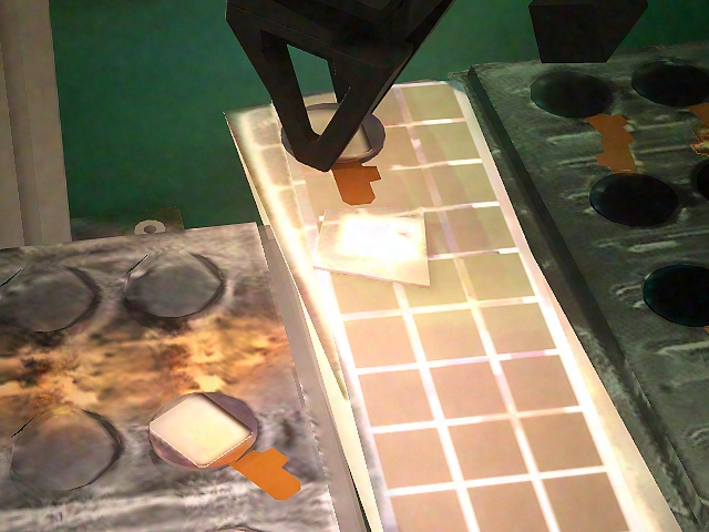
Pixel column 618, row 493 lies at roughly 25.1 inches from the camera.
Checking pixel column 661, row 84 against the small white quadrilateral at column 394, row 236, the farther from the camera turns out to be pixel column 661, row 84.
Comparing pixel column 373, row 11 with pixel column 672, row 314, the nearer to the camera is pixel column 373, row 11.
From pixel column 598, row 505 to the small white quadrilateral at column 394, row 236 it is 6.6 inches.
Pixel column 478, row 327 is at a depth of 27.8 inches.
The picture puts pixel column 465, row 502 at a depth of 24.9 inches.
